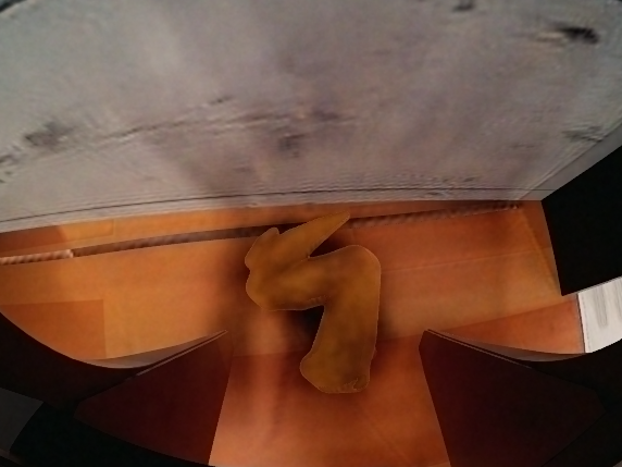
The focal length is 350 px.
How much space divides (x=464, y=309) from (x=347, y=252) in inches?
2.41

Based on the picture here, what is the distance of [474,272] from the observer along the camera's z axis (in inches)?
5.84

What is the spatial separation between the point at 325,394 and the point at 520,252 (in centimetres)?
11.2

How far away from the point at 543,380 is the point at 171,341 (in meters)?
0.138

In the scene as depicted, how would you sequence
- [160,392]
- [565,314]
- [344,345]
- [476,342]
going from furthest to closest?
[565,314], [344,345], [476,342], [160,392]

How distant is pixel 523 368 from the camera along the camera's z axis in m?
0.061

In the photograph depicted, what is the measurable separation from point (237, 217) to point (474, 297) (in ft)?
0.369

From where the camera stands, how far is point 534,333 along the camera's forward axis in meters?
0.140

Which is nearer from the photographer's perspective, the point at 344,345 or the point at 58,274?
the point at 344,345

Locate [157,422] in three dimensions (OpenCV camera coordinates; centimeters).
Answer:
(-3.4, 4.1, 6.5)

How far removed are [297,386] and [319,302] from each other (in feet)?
0.126

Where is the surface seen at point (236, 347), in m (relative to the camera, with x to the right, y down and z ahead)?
(-0.031, 0.048, 0.141)

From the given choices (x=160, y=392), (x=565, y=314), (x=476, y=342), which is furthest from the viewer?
(x=565, y=314)

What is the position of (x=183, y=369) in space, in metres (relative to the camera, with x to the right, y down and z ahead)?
(-0.033, 0.034, 0.081)

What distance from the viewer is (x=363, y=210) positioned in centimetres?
15.6

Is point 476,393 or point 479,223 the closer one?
point 476,393

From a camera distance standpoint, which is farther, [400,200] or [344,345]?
[400,200]

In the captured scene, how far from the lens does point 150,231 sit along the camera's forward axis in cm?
15.4

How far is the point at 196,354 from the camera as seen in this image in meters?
0.091

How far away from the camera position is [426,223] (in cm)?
15.5

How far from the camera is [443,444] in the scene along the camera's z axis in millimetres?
128

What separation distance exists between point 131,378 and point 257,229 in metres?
0.102

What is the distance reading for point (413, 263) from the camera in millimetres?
150
